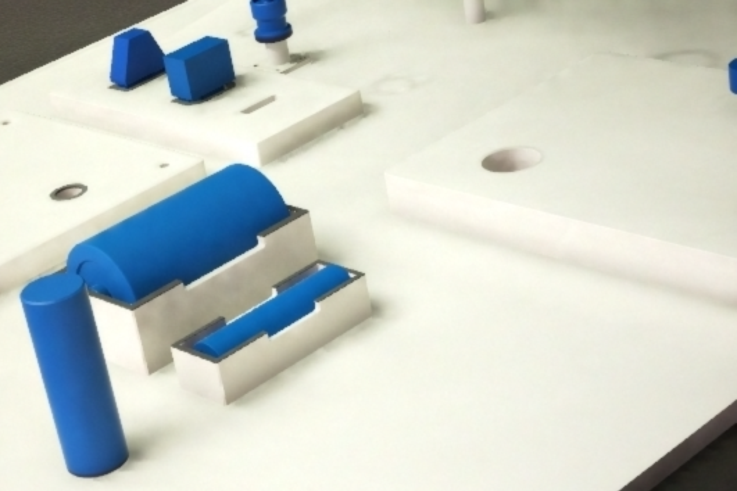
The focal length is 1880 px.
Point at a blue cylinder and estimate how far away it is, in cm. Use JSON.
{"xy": [61, 314], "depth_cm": 44.1}
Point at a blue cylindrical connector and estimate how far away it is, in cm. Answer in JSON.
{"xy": [267, 22], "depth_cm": 69.0}
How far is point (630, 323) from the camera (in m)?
0.483
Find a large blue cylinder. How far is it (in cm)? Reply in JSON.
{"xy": [168, 247], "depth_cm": 51.0}
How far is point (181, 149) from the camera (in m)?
0.647
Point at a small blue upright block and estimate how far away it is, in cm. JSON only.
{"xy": [132, 56], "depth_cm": 68.2}
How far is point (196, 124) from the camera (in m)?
0.641
